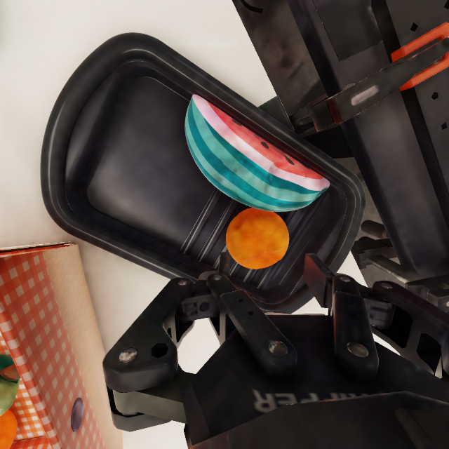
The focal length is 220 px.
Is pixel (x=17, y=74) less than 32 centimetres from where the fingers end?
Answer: Yes.
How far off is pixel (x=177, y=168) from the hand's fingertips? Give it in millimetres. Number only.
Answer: 109
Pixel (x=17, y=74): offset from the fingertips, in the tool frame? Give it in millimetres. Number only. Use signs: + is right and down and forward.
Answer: (-189, -139, +28)
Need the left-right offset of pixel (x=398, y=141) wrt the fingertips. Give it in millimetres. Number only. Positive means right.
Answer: +115
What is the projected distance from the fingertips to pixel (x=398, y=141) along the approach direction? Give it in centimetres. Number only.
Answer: 4.5
